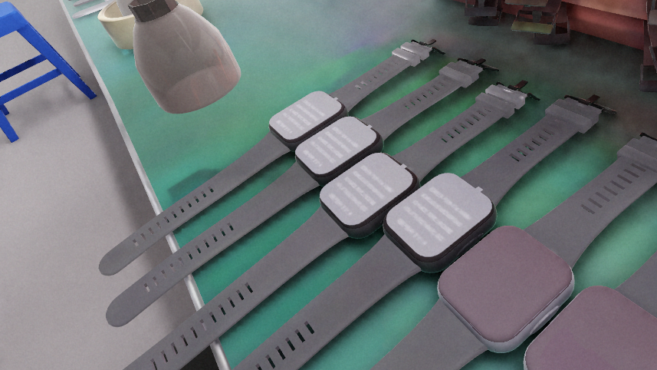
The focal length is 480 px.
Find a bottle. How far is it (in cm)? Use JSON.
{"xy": [166, 28], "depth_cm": 32.9}
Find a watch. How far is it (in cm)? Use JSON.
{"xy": [635, 321], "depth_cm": 15.6}
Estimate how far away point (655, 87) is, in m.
0.255
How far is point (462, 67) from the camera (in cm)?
29.8
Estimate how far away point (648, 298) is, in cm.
16.4
